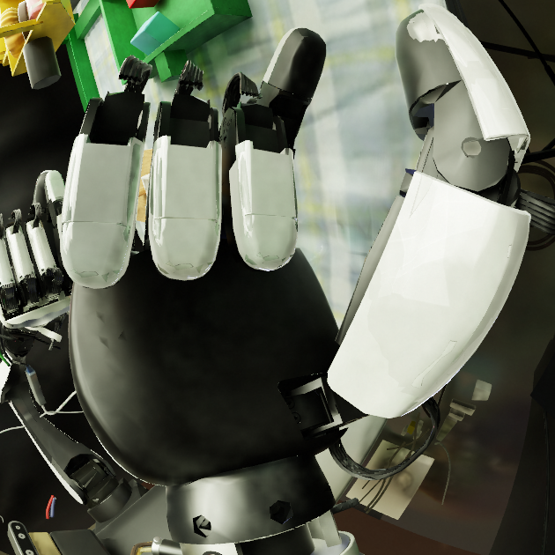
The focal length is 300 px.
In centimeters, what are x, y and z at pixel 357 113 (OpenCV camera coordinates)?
(5.3, -10.6, 17.2)

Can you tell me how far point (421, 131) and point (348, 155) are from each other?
0.14 metres

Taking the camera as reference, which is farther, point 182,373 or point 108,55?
point 108,55

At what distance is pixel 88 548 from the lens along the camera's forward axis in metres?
0.23

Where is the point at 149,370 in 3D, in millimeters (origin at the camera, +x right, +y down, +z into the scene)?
(-32, 23, 68)

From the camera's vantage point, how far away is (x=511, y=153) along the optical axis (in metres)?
0.04

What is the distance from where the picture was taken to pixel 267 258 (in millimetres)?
70

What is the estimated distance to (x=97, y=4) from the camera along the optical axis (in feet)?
0.71

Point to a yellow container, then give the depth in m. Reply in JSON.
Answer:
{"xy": [41, 37], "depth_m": 0.098}

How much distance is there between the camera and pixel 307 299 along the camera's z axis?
0.343 feet

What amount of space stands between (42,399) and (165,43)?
624 mm

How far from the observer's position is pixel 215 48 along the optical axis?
0.653 ft

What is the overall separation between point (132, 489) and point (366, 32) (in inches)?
27.55

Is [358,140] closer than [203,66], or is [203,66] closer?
[358,140]

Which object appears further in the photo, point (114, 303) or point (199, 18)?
point (199, 18)

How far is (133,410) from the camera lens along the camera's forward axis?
6.1cm

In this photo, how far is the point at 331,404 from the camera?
0.259 feet

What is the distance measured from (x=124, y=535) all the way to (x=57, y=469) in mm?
179
